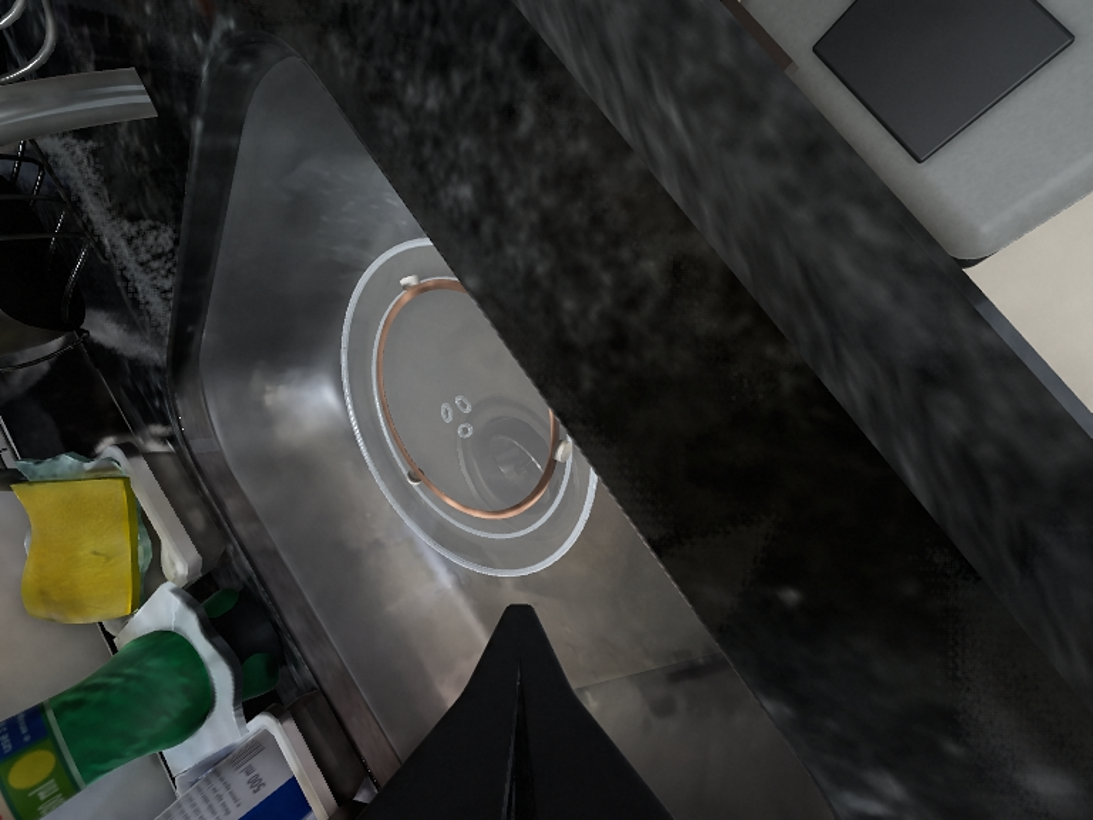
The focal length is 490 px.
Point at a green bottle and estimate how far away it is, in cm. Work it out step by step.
Pixel: (167, 684)
Endpoints: (72, 686), (116, 768)
Span in pixels = √((116 − 72)² + (768 − 686)²) = 93 px
True span ≈ 6.0 cm
Distance from the camera = focal length × true span ÷ span in pixels = 490 × 6.0 ÷ 93 = 31.6 cm
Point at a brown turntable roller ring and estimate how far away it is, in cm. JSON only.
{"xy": [413, 476], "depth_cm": 38.9}
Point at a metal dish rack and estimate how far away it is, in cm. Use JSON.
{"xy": [83, 106], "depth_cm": 19.1}
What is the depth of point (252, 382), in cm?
39.8
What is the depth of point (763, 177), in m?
0.089
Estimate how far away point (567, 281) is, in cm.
13.1
